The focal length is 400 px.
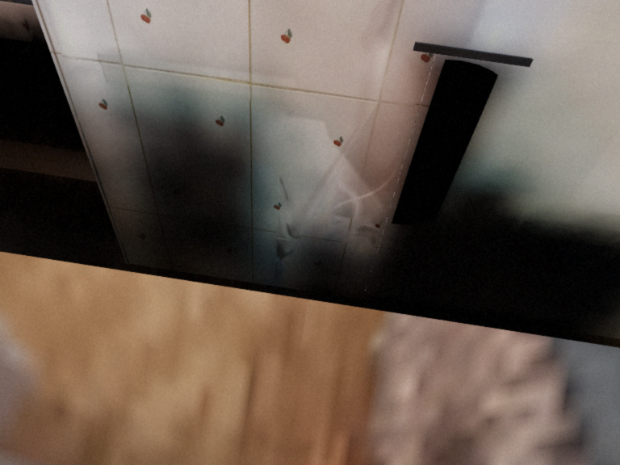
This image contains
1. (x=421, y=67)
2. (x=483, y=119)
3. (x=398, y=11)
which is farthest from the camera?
(x=483, y=119)

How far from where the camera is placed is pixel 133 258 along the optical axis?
1616 millimetres

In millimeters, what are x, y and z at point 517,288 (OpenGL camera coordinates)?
(760, -206, -1468)

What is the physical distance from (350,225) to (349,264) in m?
0.197

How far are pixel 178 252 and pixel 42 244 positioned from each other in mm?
622

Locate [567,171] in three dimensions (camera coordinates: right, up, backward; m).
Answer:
(0.713, 0.169, -1.108)

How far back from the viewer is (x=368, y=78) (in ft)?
3.264

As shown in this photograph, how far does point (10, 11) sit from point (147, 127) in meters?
0.828

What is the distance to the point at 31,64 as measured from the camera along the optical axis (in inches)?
62.24

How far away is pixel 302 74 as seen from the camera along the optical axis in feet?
3.305

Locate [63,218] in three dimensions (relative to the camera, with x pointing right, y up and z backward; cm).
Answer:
(-110.2, 6.3, -178.7)

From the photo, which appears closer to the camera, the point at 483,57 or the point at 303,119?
the point at 483,57

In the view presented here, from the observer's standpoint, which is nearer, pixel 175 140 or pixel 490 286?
pixel 175 140

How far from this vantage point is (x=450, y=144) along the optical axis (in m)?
1.094

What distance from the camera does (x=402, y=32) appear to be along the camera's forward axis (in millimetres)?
911

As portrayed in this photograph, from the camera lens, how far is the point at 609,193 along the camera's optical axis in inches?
44.90

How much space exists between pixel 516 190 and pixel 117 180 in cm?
125.5

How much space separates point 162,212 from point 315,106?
691 millimetres

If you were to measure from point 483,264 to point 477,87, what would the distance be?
660mm

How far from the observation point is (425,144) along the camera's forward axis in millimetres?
1102

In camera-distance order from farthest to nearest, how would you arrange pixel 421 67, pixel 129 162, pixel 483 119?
pixel 129 162 → pixel 483 119 → pixel 421 67

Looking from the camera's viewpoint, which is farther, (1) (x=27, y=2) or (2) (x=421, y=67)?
(1) (x=27, y=2)

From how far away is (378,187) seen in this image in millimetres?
1225
